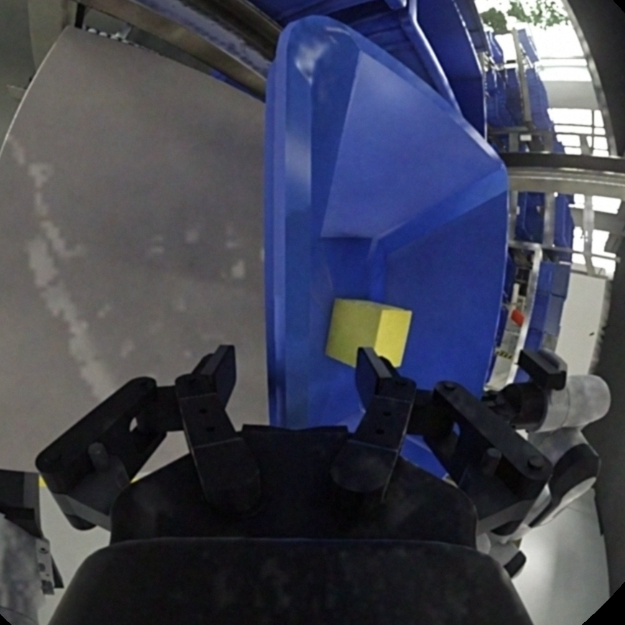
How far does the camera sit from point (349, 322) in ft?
0.94

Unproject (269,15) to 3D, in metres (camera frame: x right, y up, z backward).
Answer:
(-0.047, 0.371, -0.239)

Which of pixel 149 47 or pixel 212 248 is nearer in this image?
pixel 212 248

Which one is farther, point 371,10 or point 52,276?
point 371,10

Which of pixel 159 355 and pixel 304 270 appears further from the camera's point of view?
pixel 159 355

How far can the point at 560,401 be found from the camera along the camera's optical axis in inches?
12.71

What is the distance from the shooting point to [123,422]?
7.6cm

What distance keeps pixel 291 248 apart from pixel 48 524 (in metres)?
1.76

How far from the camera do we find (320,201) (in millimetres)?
210

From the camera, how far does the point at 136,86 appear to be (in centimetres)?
21.7

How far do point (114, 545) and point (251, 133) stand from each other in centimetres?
40.4

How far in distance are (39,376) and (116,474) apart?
0.29m

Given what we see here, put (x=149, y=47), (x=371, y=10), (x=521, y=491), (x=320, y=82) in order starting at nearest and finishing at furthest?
(x=521, y=491) < (x=320, y=82) < (x=371, y=10) < (x=149, y=47)

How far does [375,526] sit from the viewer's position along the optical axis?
4.8 centimetres

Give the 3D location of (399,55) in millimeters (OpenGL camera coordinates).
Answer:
(119, 327, -273)

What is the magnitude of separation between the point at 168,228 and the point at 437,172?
28.1 cm

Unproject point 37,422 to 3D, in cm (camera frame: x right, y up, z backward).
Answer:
(-30.9, -13.2, -22.2)

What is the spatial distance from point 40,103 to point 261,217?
309 millimetres

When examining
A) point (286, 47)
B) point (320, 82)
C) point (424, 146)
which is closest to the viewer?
point (286, 47)

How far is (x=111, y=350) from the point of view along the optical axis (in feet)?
0.91

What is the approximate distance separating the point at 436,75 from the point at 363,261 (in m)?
0.27

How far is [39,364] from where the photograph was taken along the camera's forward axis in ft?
0.72

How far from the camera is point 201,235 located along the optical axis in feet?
1.06
